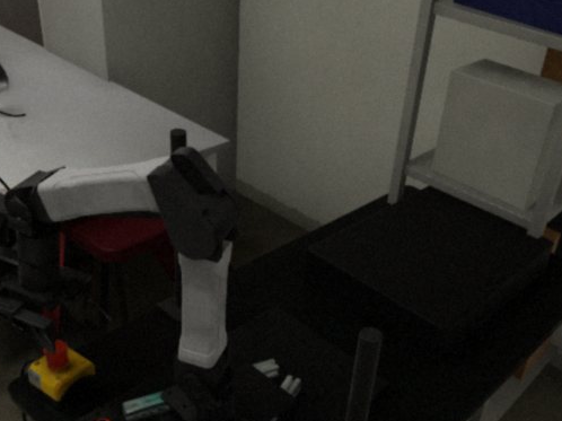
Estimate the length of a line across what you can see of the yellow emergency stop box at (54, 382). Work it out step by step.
Actual size ≈ 10.3 cm
Edges: (36, 395), (88, 360)
Size in pixels = √((88 - 36)² + (395 - 360)²) = 63 px
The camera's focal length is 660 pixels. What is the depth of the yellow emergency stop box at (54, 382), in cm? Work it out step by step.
Distance = focal length × actual size / size in pixels = 660 × 10.3 / 63 = 107.9 cm
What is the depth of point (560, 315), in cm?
147.8
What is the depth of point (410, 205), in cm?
163.7
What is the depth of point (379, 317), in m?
1.354
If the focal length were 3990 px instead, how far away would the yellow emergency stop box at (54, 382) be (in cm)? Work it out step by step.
Distance = focal length × actual size / size in pixels = 3990 × 10.3 / 63 = 652.3 cm
